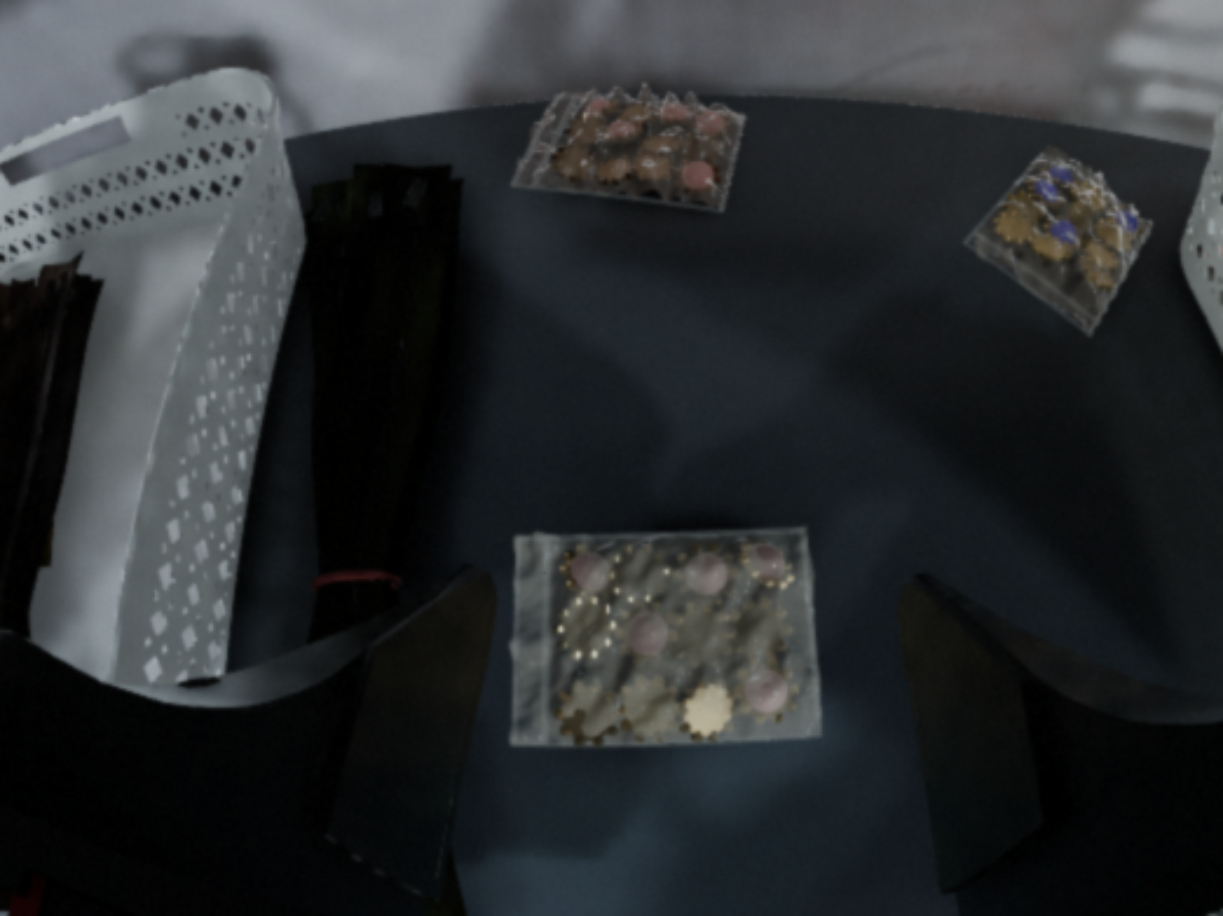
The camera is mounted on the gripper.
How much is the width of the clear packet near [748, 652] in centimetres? about 8.2 cm
